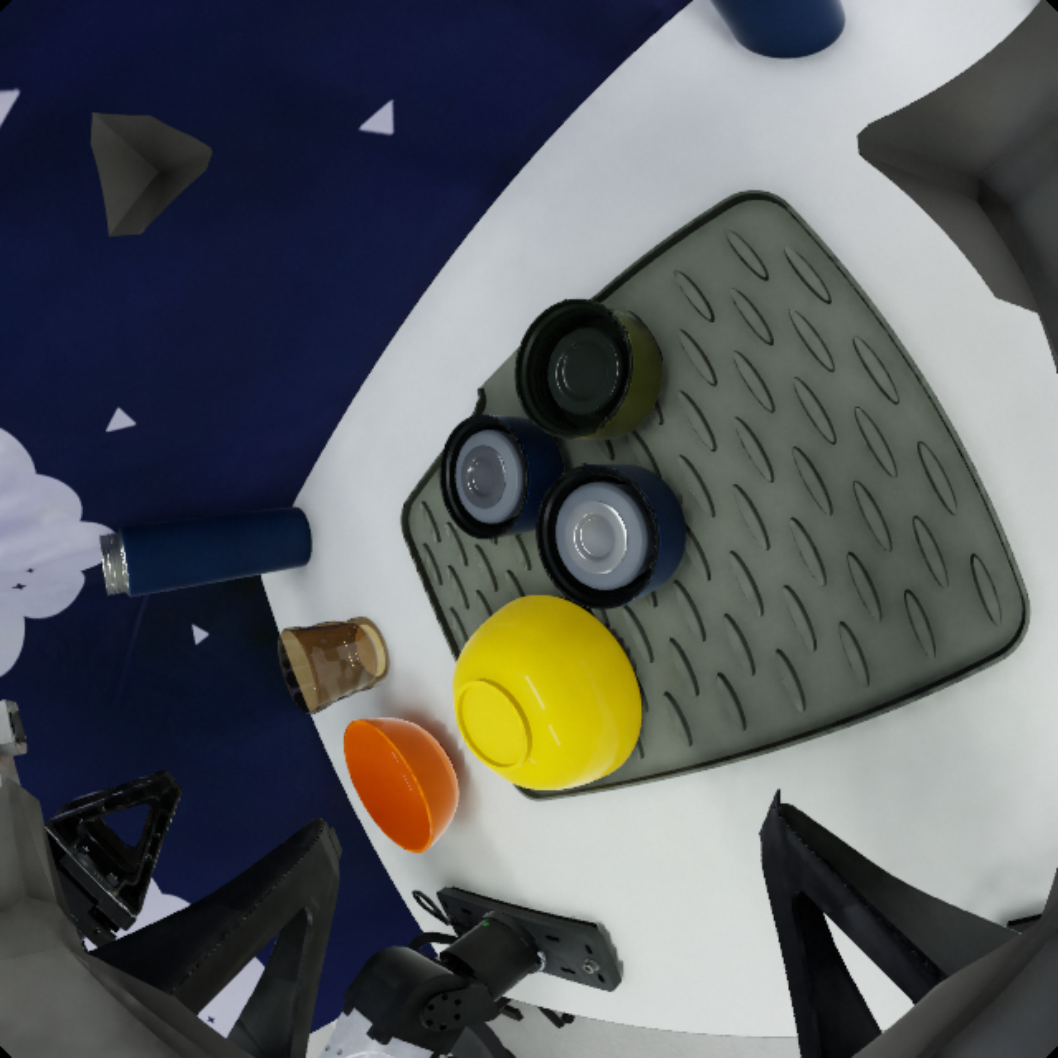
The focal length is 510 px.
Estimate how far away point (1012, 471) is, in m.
0.132
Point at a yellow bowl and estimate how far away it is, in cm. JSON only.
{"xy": [534, 714], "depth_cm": 23.3}
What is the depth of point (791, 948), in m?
0.066
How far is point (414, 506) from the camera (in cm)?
36.1
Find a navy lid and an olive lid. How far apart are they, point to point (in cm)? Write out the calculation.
Navy lid: pixel (630, 539), depth ≈ 21.3 cm
Olive lid: pixel (577, 361), depth ≈ 23.0 cm
Offset in the image plane ≈ 8.6 cm
Depth offset = 23.0 − 21.3 = 1.7 cm
Total distance = √(offset in the image plane² + depth offset²) = √(8.6² + 1.7²) = 8.8 cm
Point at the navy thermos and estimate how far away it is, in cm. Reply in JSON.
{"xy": [280, 529], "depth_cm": 45.7}
